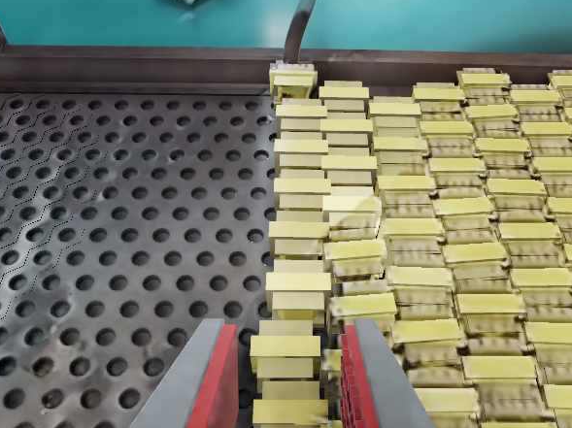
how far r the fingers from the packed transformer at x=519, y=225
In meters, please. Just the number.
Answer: 0.08
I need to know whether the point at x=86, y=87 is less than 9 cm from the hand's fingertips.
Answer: No.
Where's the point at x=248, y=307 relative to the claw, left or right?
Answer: left
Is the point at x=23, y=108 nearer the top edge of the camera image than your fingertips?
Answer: Yes.
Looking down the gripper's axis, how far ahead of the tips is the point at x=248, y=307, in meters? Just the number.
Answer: 0.04
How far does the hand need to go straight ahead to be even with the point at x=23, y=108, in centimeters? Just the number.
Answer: 10
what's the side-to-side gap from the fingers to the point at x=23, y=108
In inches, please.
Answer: left: 4
